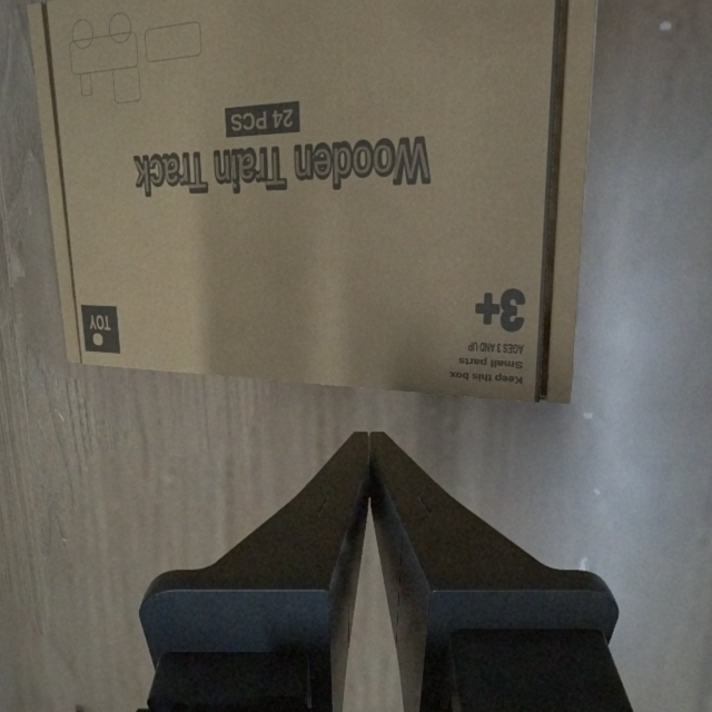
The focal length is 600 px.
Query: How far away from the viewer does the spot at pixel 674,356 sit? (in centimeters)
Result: ~24 cm.
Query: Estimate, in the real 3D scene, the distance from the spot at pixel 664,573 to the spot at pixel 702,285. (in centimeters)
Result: ~12 cm.
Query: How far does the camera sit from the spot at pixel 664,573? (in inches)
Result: ~10 in.
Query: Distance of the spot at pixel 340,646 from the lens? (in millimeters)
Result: ~111 mm.
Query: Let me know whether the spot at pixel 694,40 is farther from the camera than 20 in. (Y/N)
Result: N.
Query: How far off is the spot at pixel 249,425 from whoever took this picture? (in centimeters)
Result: ~31 cm.
